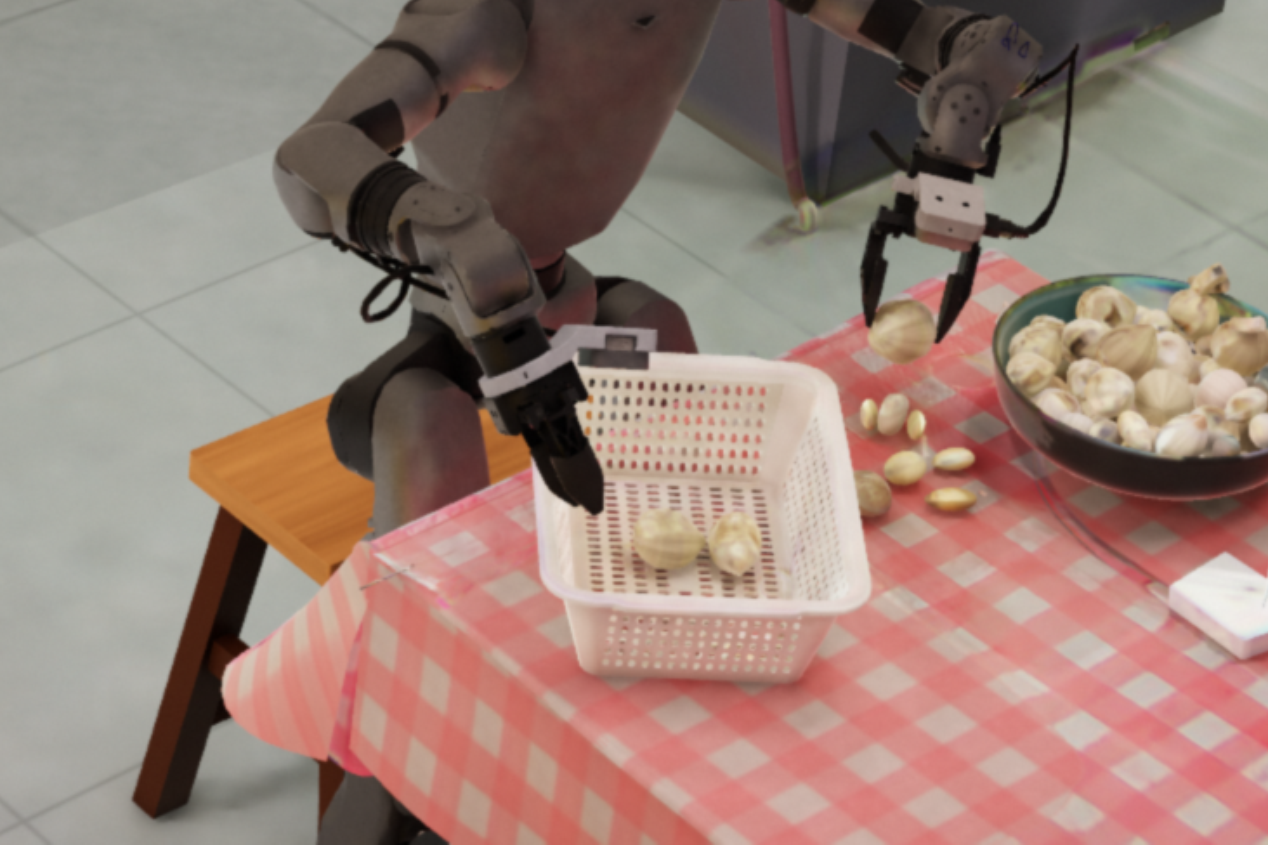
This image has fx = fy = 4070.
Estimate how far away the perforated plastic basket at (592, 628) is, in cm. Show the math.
True size ≈ 23.4 cm
Edges: (535, 517), (860, 517)
Size in pixels = 860 - 535 = 325 px
Depth = focal length * true size / size in pixels = 4070 * 23.4 / 325 = 293.0 cm
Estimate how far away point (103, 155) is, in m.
4.777
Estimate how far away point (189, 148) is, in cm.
480.9
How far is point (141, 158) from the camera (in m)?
4.779
